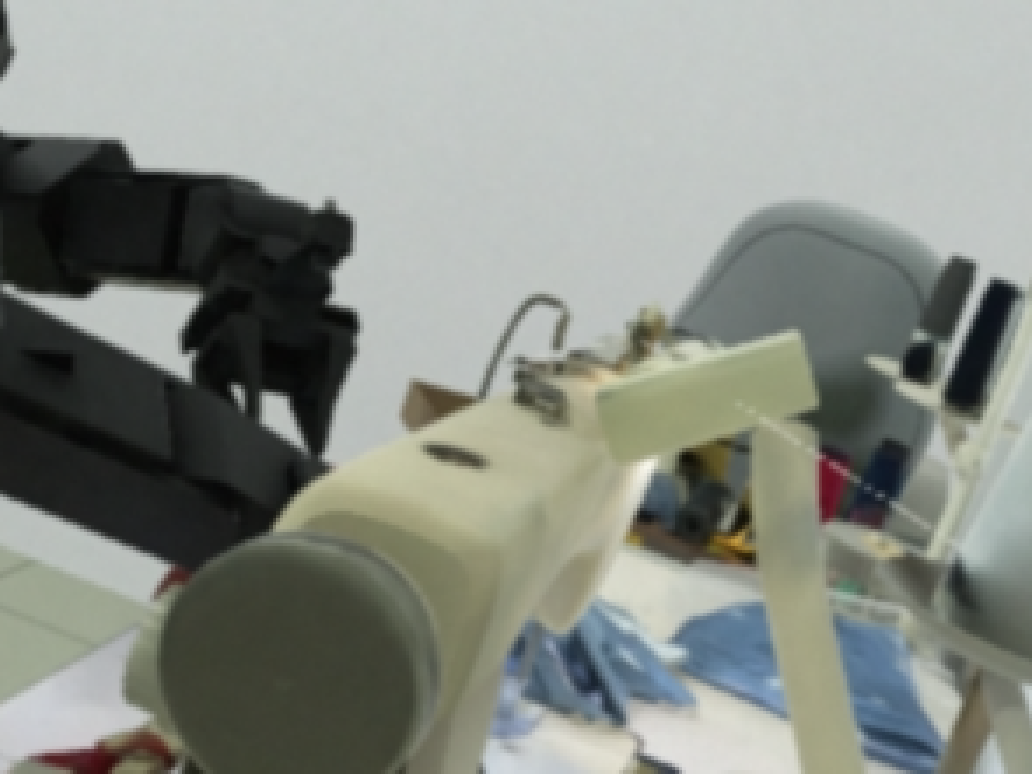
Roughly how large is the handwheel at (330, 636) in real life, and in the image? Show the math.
Physical size ≈ 9.9 cm
Edge pixels: (201, 766), (400, 567)
Apparent size = √((400 − 201)² + (766 − 567)²) = 281 px
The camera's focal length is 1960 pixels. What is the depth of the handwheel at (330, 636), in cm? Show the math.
Depth = focal length × physical size / apparent size = 1960 × 9.9 / 281 = 69.1 cm
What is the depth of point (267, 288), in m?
1.26
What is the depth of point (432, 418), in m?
1.70
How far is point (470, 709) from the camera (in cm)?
78.0
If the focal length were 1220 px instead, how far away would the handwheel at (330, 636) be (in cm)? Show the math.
Depth = focal length × physical size / apparent size = 1220 × 9.9 / 281 = 43.0 cm
